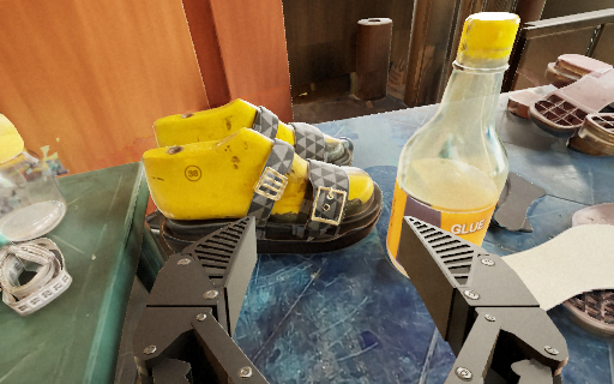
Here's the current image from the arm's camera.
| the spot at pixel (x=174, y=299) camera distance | 10.9 cm |
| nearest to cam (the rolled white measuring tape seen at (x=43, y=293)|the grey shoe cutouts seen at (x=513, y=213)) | the rolled white measuring tape |
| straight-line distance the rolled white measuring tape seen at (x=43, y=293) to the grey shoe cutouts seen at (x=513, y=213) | 55.1 cm |
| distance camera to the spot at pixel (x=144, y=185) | 55.4 cm |
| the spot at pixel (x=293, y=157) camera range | 34.8 cm |
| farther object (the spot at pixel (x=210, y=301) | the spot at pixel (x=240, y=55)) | the spot at pixel (x=240, y=55) |
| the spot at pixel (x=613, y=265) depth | 32.0 cm |
